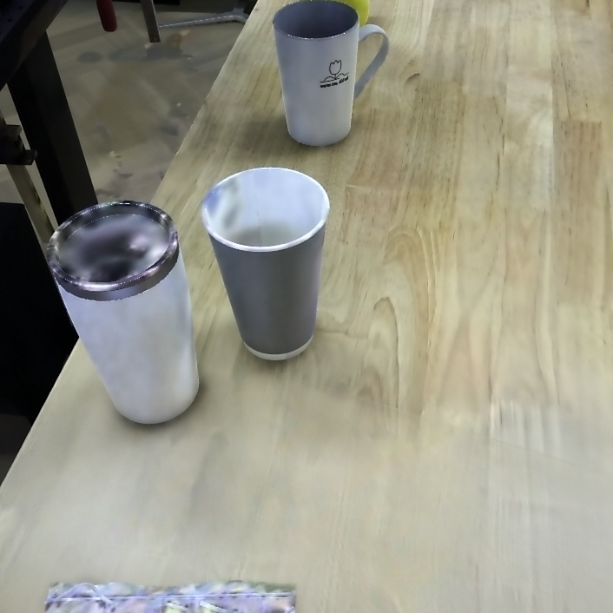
Which of these is closer to the viewer: the grey paper cup at column 277, row 313 or the white mug at column 332, row 54?
grey paper cup
Please tell me the depth of the white tumbler at column 148, row 371 as seen from the camera. (Unit: cm) Roughly is fine.
54
Report the depth value at the spot at pixel column 593, row 511. (Unit: cm) Roughly is fine.
53
If I'm looking through this camera, how far away is the spot at pixel column 469, row 432 in cm? Roughly is fine.
57
Tell me how far into the scene the spot at pixel column 472, row 300 sits, measured from the camera. (Unit: cm) Roughly is fine.
66
Depth estimate for the spot at pixel column 159, row 147, please. (Unit: cm) Roughly is fine.
200
Please tell me whether the spot at pixel column 36, row 88 or the spot at pixel column 430, row 181 is farther from the camera.
spot at pixel column 36, row 88
So is the spot at pixel column 311, row 23 further from the camera than 30 cm, would you say?
yes
